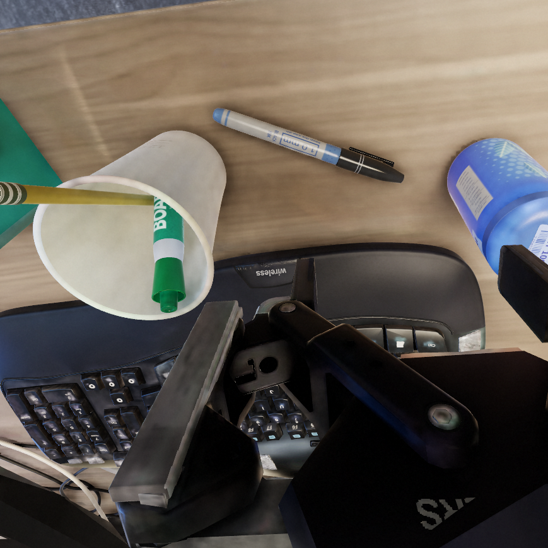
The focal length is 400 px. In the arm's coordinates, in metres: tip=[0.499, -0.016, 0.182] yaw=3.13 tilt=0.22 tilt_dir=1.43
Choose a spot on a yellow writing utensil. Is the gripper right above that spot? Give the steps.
Yellow writing utensil: pixel (81, 196)
Going straight down, the gripper lands at: (373, 149)
Gap right in the picture: about -0.139 m
Gap up in the picture: about 0.031 m (as if seen from straight overhead; perspective puts the point's pixel below the landing spot)
Picture right, in the arm's axes = (cos(yaw), sin(yaw)) = (cos(3.13), sin(3.13)) = (-1.000, 0.012)
Picture up, in the arm's axes = (-sin(yaw), cos(yaw)) = (-0.012, -1.000)
Move = gap right * picture right + gap up * picture up = -0.139 * (-1.000, 0.012) + 0.031 * (-0.012, -1.000) = (0.139, -0.033) m
New position = tip + move = (0.499, -0.016) + (0.139, -0.033) = (0.638, -0.049) m
Distance to move = sqrt(0.139^2 + (-0.033)^2) = 0.143 m
Lined up (within 0.02 m)? 0.143 >= 0.02, so no
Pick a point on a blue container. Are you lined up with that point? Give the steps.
Blue container: pixel (485, 171)
Going straight down, the gripper lands at: (373, 149)
Gap right in the picture: about 0.063 m
Gap up in the picture: about 0.001 m
Picture right, in the arm's axes = (cos(yaw), sin(yaw)) = (cos(3.13), sin(3.13)) = (-1.000, 0.012)
Picture up, in the arm's axes = (-sin(yaw), cos(yaw)) = (-0.012, -1.000)
Move = gap right * picture right + gap up * picture up = 0.063 * (-1.000, 0.012) + 0.001 * (-0.012, -1.000) = (-0.063, 0.000) m
New position = tip + move = (0.499, -0.016) + (-0.063, 0.000) = (0.436, -0.016) m
Distance to move = sqrt((-0.063)^2 + 0.000^2) = 0.063 m
Lined up (within 0.02 m)? 0.063 >= 0.02, so no
